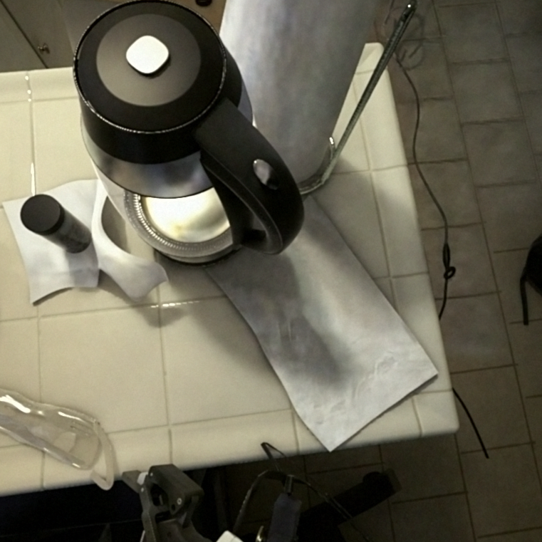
Could you estimate how much farther the small shaker jar located at (68, 238) is from the camera than the metal paper towel rack located at (374, 79)? 80 millimeters.
The spot at pixel (271, 125) or the clear electric kettle located at (172, 82): which one is nearer the camera? The clear electric kettle located at (172, 82).
What's the straight distance from the white paper sheet located at (332, 322) over to the small shaker jar located at (68, 238)? 338 millimeters.
Checking: how far is the clear packaged utensils located at (69, 431) from my camera right now? 364 millimeters.
Quick one: depth of the white paper sheet located at (332, 322)? 434 millimeters.
Estimate depth: the spot at pixel (538, 372). 1404 millimeters.
Which object has the greater depth, the spot at pixel (268, 374) or the spot at pixel (369, 520)? The spot at pixel (369, 520).
Give me the depth of the spot at pixel (90, 137). 247 millimeters.
